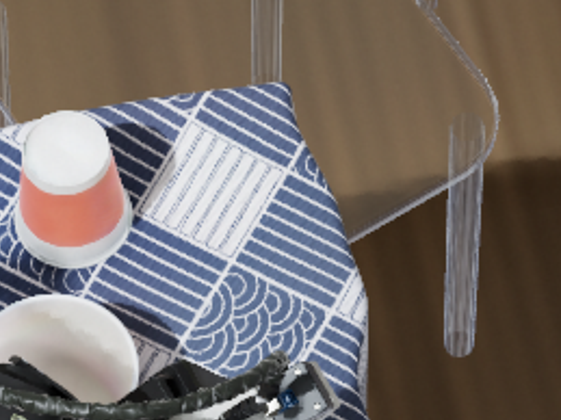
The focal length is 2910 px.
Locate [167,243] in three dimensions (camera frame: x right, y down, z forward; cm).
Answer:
(-7.3, 2.2, 189.7)

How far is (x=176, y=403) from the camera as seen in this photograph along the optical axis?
1.391 m

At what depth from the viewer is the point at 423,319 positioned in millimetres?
2707

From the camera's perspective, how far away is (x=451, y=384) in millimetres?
2676

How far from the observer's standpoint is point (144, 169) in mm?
1923

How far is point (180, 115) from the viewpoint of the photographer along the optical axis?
1936 millimetres

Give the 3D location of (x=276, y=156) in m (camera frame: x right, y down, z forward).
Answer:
(-0.003, -0.035, 1.927)

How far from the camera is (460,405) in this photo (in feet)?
8.747

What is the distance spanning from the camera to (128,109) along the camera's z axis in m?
1.936

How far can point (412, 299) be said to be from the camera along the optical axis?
271.7 cm
